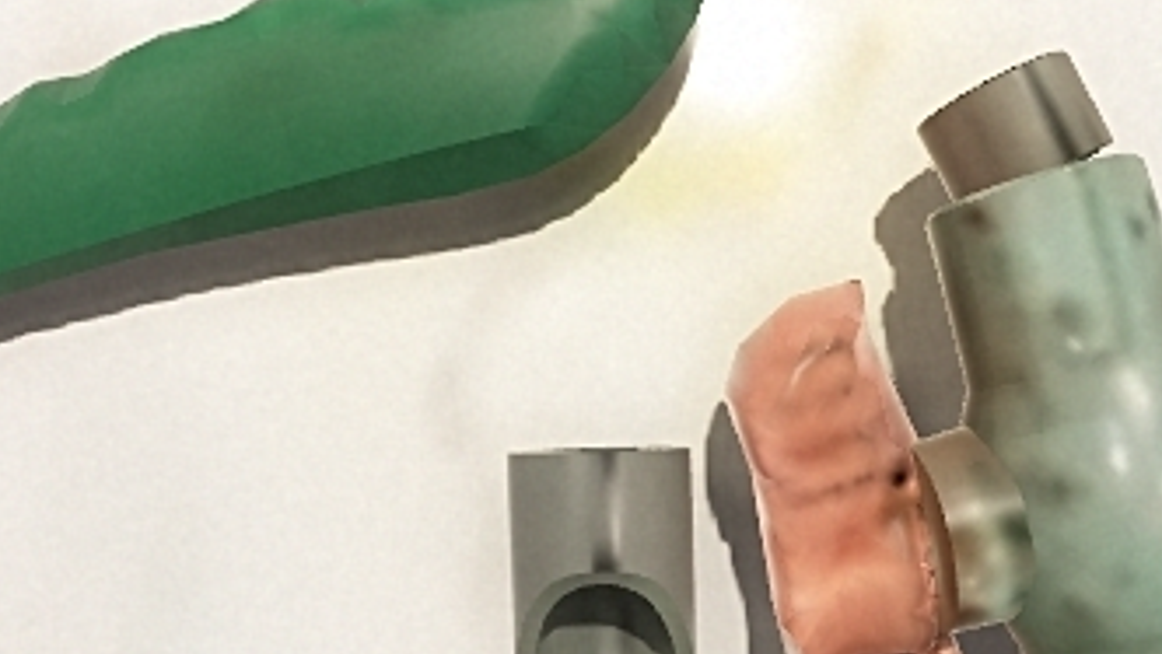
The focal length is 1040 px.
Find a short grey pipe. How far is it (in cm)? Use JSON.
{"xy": [589, 596], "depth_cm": 13.9}
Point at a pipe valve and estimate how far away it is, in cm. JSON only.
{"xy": [1076, 470], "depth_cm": 10.7}
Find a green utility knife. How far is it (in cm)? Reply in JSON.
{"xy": [484, 33], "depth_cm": 12.7}
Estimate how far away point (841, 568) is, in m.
0.117
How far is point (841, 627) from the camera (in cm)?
11.7
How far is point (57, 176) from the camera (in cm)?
12.8
